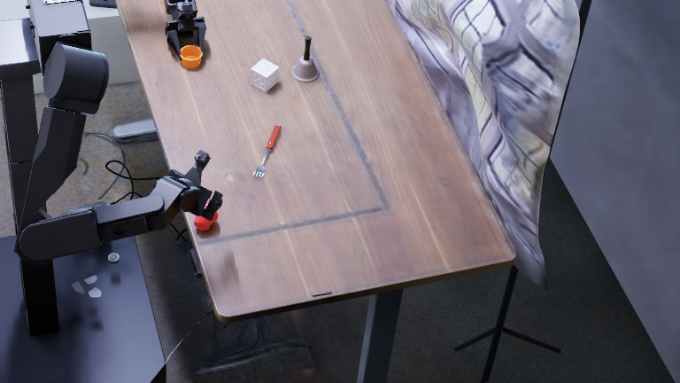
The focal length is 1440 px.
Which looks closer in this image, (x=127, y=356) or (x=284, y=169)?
(x=284, y=169)

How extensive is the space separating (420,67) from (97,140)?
139.2 centimetres

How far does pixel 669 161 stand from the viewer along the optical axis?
412.6 centimetres

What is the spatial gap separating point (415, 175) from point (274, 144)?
36.5 cm

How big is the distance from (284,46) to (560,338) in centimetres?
128.2

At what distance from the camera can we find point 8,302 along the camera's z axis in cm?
400.3

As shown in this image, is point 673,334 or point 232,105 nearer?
point 232,105

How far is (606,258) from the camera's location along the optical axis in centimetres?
463.0

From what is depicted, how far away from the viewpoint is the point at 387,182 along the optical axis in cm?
357.9

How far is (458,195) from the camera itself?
3.568 m

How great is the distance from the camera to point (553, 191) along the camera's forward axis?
482.3 cm

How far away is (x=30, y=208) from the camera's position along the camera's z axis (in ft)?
10.127

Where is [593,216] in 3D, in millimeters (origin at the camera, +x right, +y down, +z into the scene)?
(824, 82, 4673)

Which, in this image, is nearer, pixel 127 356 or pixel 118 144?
pixel 127 356

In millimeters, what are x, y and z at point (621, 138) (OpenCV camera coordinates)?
(859, -161, 4395)

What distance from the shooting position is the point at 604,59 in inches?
173.83

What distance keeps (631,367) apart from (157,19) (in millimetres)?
1755

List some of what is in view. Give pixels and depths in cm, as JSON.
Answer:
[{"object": "fork", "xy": [278, 128], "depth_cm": 366.1}, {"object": "white block", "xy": [261, 76], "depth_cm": 373.9}, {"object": "handbell", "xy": [310, 72], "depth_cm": 379.3}]
